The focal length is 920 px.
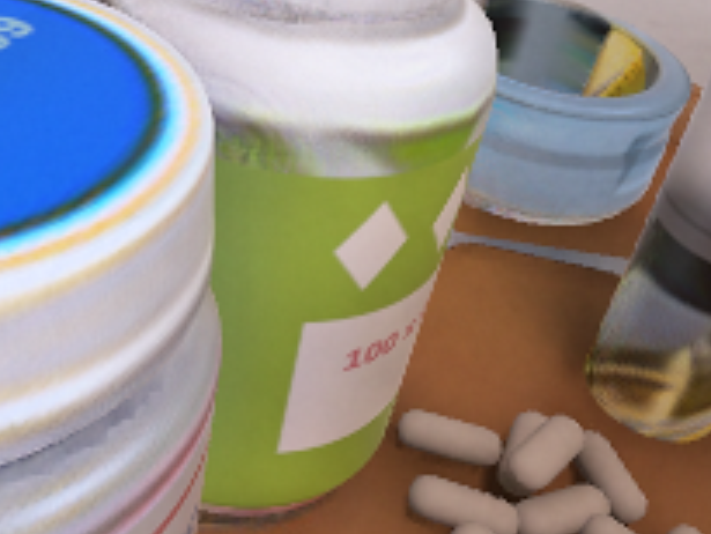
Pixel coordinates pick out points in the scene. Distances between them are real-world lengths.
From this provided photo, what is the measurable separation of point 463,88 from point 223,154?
0.030 metres

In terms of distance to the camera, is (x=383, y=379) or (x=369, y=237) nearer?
(x=369, y=237)

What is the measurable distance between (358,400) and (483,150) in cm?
10.2

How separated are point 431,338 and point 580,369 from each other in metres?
0.032

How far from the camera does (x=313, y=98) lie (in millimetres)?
100

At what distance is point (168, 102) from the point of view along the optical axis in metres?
0.071

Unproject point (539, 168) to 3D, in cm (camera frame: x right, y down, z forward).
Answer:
(4.4, -2.4, 21.9)

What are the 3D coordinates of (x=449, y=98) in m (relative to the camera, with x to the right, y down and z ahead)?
(0.011, -0.020, 0.108)

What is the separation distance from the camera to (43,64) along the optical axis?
0.236 ft

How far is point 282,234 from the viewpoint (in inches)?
4.31

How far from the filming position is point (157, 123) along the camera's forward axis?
2.68 inches

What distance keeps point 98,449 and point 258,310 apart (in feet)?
0.166

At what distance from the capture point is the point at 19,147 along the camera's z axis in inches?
2.47

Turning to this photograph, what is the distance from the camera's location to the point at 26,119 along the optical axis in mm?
65

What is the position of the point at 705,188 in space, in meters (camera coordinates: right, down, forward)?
(0.058, -0.013, 0.152)

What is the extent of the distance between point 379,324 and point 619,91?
0.161 m

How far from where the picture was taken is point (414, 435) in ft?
0.538

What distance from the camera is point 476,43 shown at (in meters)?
0.114
